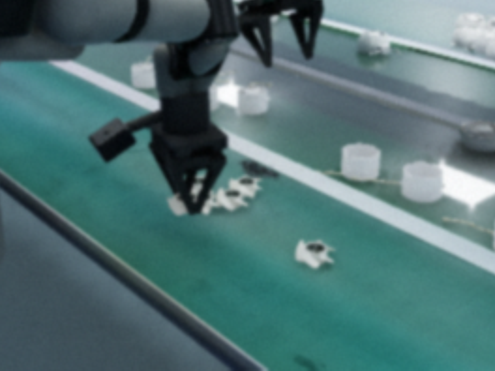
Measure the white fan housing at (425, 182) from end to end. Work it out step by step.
True size ≈ 5.4 cm
Endpoints: (399, 182), (442, 182)
Apparent size = 442 - 399 = 43 px
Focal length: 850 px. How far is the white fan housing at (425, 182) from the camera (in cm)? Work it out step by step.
Distance from the camera = focal length × true size / apparent size = 850 × 5.4 / 43 = 106.7 cm
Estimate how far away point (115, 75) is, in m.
1.614
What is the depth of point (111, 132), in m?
0.931
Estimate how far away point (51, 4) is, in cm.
63.7
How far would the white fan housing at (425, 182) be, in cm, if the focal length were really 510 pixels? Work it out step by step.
Distance from the camera = focal length × true size / apparent size = 510 × 5.4 / 43 = 64.0 cm
